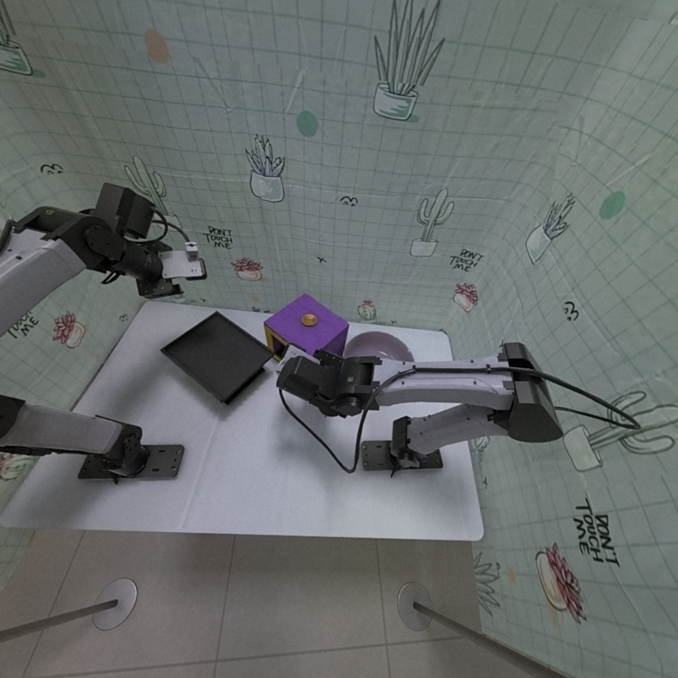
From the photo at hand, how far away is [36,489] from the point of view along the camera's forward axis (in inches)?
22.79

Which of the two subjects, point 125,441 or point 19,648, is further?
point 19,648

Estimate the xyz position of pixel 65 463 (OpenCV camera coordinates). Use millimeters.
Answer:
(-615, 279, 613)

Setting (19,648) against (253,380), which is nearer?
(253,380)

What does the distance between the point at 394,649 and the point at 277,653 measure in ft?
1.385

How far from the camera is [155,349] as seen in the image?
81.1 cm

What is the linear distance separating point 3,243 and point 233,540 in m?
1.259

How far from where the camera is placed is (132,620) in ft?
3.206

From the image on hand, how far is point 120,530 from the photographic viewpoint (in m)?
0.552

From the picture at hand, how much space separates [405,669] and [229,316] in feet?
4.558

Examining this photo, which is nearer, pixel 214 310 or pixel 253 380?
pixel 253 380

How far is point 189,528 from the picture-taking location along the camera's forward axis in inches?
22.21

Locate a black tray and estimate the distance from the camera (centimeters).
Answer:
(204, 361), 68.7 centimeters

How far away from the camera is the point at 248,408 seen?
2.391 feet

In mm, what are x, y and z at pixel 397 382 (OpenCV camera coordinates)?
(84, 62, 393)

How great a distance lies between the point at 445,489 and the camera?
65.6 centimetres

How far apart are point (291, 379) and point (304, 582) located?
1.109m

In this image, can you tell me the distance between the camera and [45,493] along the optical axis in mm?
576
